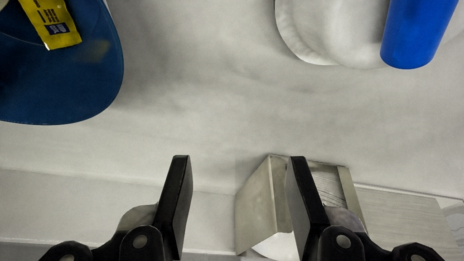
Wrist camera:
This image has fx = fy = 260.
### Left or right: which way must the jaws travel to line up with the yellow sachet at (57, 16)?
For the yellow sachet at (57, 16), it's left.

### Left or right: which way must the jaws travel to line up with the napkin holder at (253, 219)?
For the napkin holder at (253, 219), it's right.

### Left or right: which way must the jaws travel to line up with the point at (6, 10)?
For the point at (6, 10), it's left.

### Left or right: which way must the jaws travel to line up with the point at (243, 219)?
For the point at (243, 219), it's right.

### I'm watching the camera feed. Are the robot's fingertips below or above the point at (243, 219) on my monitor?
The robot's fingertips appear above the point at (243, 219) in the picture.

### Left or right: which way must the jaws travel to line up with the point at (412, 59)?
For the point at (412, 59), it's right.

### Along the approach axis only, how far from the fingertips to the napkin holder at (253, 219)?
About 0.158 meters, forward only.

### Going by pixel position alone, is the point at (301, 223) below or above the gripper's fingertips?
The point at (301, 223) appears below the gripper's fingertips in the shot.

